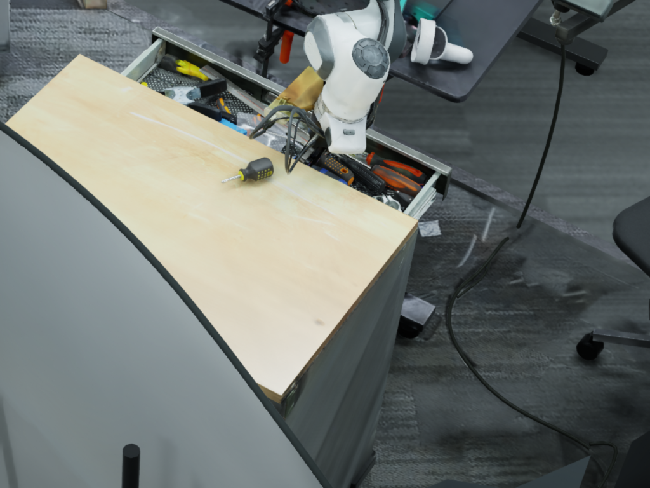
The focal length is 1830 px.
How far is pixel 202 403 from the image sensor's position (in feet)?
7.879

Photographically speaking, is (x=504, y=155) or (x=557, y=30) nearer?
(x=557, y=30)

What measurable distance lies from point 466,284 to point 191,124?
1.174 meters

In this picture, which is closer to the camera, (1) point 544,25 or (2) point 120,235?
(2) point 120,235

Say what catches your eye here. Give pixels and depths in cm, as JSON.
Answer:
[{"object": "hand controller", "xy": [433, 47], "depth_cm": 352.0}, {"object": "metal ruler", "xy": [239, 91], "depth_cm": 347.5}]

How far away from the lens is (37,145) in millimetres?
3186

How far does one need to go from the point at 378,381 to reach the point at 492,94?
4.714 feet

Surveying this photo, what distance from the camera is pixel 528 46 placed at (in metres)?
4.811

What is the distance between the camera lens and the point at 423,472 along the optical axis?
3.878 metres

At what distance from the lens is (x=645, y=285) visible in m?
4.295

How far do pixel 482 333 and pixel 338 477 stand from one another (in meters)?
0.772

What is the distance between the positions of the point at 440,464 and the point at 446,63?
889 millimetres

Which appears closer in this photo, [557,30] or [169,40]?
[557,30]

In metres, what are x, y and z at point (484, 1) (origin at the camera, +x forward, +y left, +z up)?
(3.679, -0.319, 0.486)

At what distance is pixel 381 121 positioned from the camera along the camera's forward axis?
4.566 metres

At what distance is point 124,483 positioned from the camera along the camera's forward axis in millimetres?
2517

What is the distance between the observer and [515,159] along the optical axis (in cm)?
452.5

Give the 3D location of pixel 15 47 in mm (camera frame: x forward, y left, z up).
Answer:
(4608, 778, 492)
